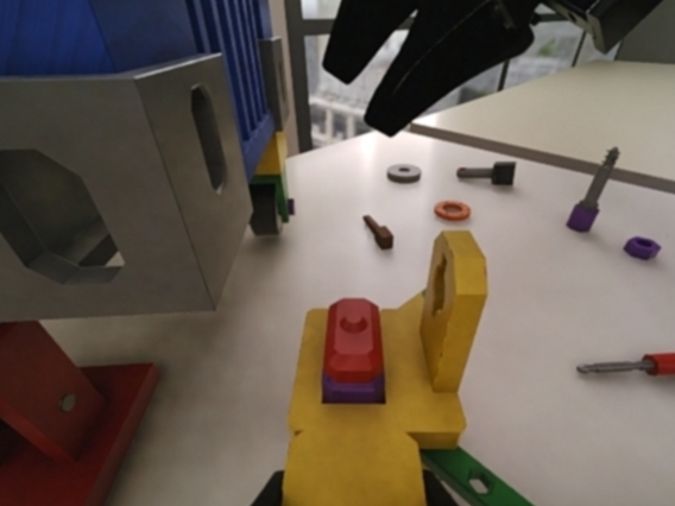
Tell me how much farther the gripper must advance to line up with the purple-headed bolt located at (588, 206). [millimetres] Roughly 229 millimetres.
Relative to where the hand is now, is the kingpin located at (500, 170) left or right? Right, as far as I can tell.
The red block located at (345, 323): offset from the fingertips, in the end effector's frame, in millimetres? The fingertips will meet the red block located at (345, 323) after a gripper-frame move of 3 millimetres to the left, 56 millimetres up and 19 millimetres forward.
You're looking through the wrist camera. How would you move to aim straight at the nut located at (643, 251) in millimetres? Needs 263 millimetres to the right and 80 millimetres up to point at the nut located at (643, 251).
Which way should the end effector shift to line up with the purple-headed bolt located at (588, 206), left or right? Right, that's it.
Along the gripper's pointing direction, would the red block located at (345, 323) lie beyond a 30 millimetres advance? No
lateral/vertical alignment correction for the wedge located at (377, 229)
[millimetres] Roughly 25 millimetres to the right and 100 millimetres up.
